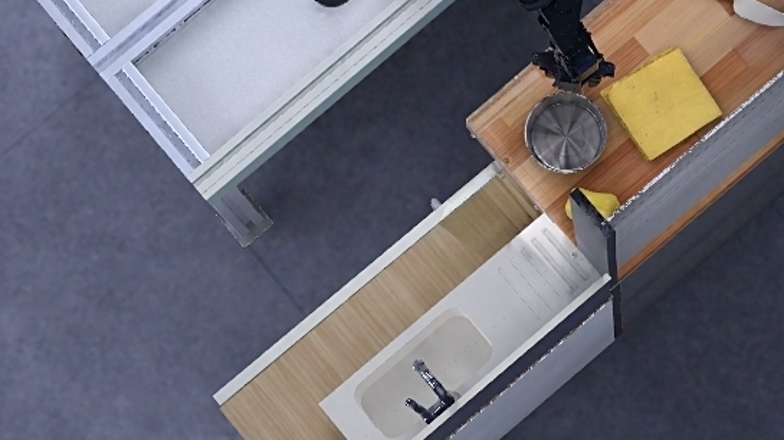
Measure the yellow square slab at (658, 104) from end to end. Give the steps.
Physical size ≈ 11.1 cm
Edge pixels: (624, 127), (699, 77)
Size in the image = sqrt((699 - 624)^2 + (127 - 77)^2) = 90 px
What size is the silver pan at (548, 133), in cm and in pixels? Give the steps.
Physical size ≈ 10.1 cm
Edge pixels: (528, 150), (602, 114)
Size in the image = sqrt((602 - 528)^2 + (150 - 114)^2) = 82 px
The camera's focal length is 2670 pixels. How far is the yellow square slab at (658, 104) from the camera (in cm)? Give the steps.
Depth = focal length * physical size / size in the image = 2670 * 11.1 / 90 = 329.3 cm
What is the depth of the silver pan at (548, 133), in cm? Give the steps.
Depth = focal length * physical size / size in the image = 2670 * 10.1 / 82 = 328.9 cm
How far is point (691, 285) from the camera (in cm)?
374.7
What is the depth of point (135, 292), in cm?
379.5
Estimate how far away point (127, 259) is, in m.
3.807
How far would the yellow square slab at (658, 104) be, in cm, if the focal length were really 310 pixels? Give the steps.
Depth = focal length * physical size / size in the image = 310 * 11.1 / 90 = 38.2 cm
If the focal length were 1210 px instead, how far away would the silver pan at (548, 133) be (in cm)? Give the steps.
Depth = focal length * physical size / size in the image = 1210 * 10.1 / 82 = 149.0 cm
